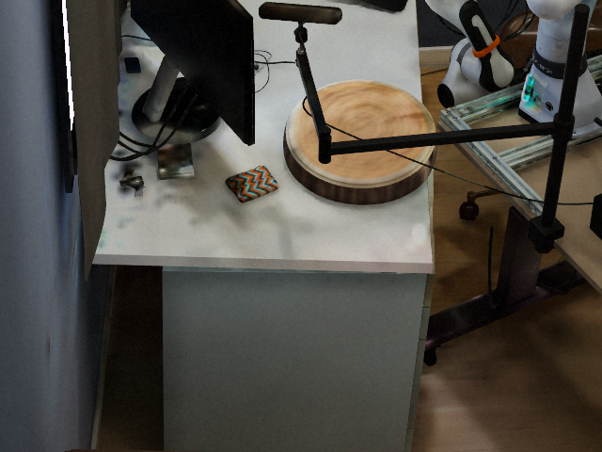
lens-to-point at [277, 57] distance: 15.3 feet
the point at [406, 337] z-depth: 14.3 feet
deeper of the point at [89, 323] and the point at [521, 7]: the point at [521, 7]
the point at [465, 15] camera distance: 15.1 feet
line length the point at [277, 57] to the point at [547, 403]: 3.6 feet
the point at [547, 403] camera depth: 16.0 feet
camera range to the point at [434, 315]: 16.2 feet
